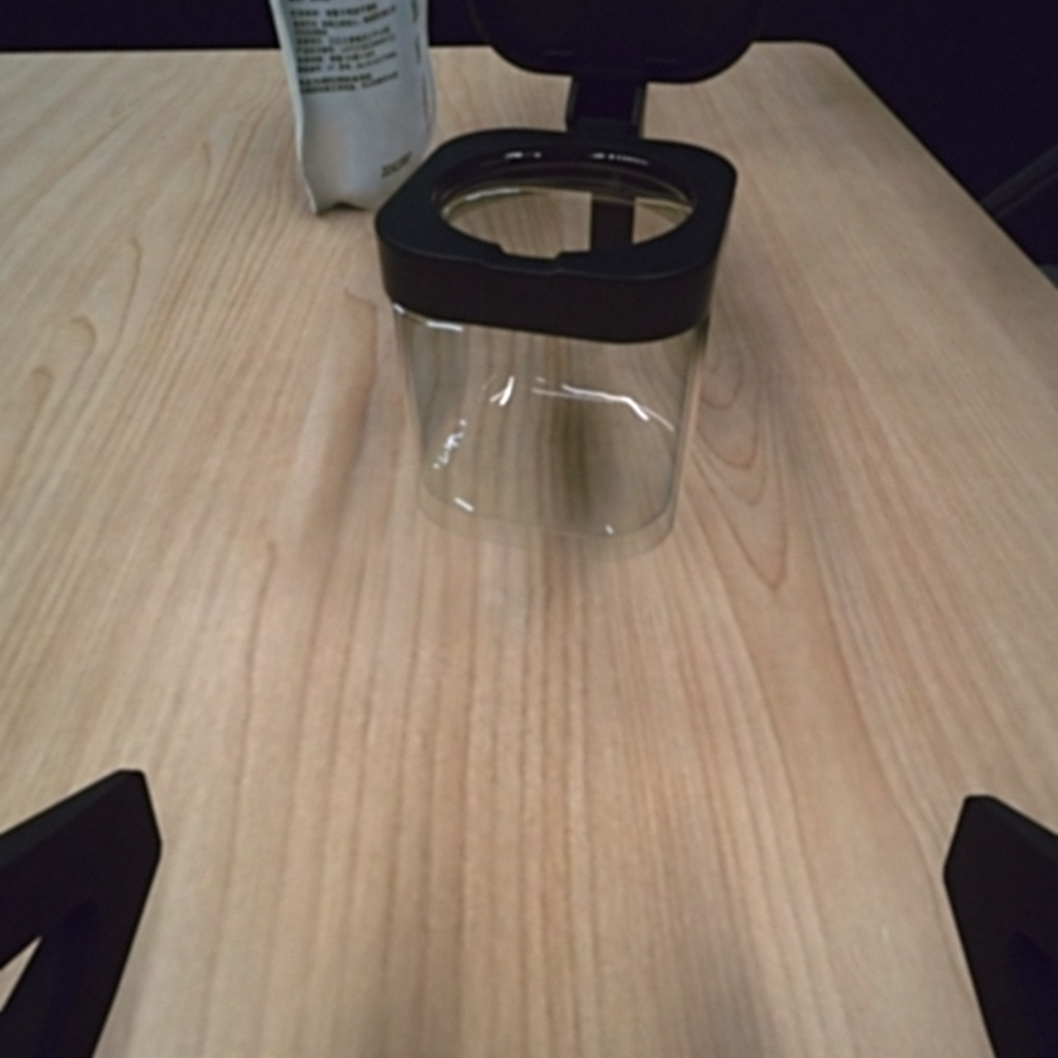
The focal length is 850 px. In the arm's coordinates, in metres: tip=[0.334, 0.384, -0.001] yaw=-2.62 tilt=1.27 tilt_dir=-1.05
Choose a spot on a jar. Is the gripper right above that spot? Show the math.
Jar: pixel (537, 309)
Where the gripper would land: (546, 987)
Gap right in the image ≈ -0.004 m
Gap up in the image ≈ 0.101 m
Image right, in the arm's axes = (cos(yaw), sin(yaw)) = (cos(-2.62), sin(-2.62)) = (-0.867, -0.498)
Image up, in the arm's axes = (-sin(yaw), cos(yaw)) = (0.498, -0.867)
Move = gap right × image right + gap up × image up = -0.004 × (-0.867, -0.498) + 0.101 × (0.498, -0.867) = (0.054, -0.086) m
Goal = tip + move = (0.334, 0.384) + (0.054, -0.086) = (0.388, 0.298) m
Length of the move = √(0.054² + (-0.086)²) = 0.102 m
Lined up (within 0.02 m)? 0.102 ≥ 0.02, so no
